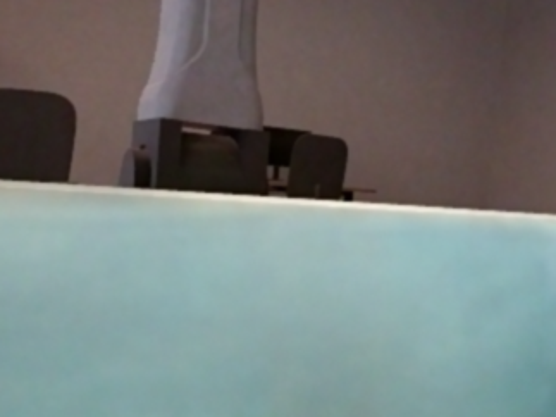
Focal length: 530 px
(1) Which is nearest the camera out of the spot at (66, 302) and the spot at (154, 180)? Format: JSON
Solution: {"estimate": "spot at (66, 302)"}
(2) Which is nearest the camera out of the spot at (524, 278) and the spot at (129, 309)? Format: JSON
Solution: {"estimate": "spot at (129, 309)"}
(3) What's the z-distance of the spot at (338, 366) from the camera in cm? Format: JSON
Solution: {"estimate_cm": 10.5}
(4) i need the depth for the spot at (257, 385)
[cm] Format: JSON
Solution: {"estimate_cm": 10.0}
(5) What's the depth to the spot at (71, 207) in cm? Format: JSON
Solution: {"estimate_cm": 9.4}
